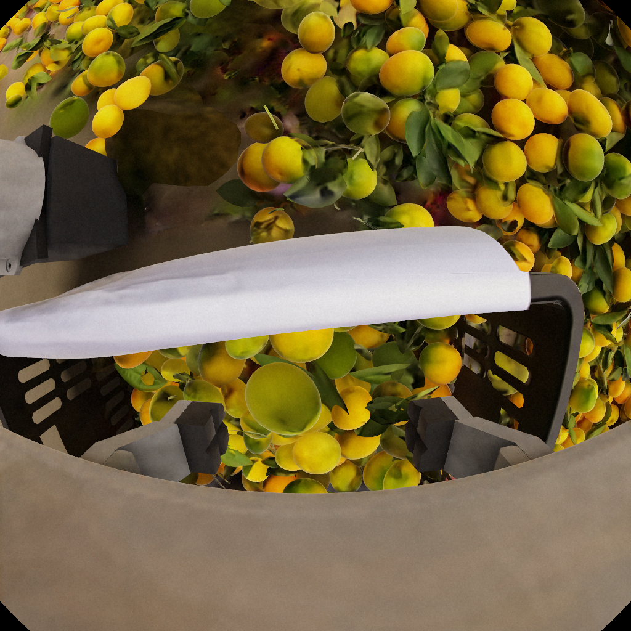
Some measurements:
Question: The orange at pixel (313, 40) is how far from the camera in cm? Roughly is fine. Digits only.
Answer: 22

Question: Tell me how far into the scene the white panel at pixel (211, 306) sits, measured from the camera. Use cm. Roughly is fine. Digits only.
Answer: 13

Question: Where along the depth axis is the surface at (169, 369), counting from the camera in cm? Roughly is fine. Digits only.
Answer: 33

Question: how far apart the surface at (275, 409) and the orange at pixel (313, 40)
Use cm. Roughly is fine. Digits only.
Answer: 38

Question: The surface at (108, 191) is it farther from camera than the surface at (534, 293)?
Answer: yes

